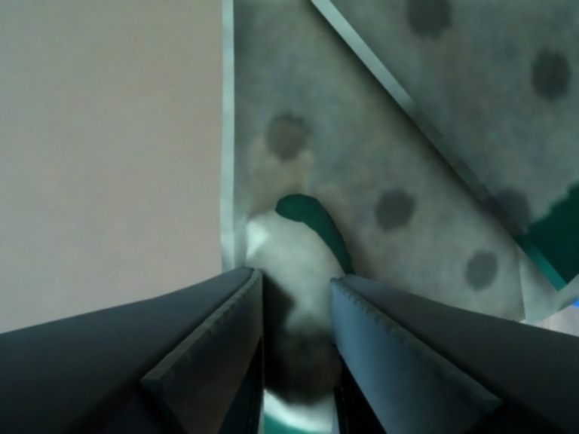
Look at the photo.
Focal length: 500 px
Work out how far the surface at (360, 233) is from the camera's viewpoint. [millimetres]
about 91 millimetres
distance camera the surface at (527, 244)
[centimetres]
about 8.7 centimetres
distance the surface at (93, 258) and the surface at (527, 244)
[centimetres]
about 30.0 centimetres
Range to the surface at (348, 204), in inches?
about 3.5 inches
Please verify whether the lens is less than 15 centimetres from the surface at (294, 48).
yes
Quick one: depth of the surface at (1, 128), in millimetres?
about 287 millimetres
